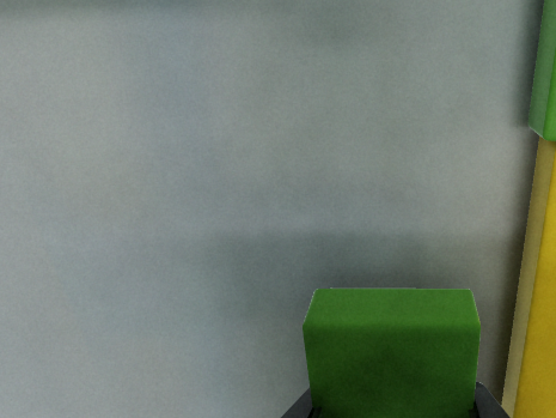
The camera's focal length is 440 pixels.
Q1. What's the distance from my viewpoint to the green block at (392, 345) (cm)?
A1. 7.2 centimetres.

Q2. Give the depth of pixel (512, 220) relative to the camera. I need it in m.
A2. 0.089 metres.

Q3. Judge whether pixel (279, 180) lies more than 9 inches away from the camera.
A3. No.

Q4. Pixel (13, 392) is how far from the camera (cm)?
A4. 14.7 centimetres.

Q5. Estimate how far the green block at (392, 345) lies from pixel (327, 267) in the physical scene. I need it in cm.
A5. 3.6 centimetres.

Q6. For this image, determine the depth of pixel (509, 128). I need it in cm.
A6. 8.3 centimetres.

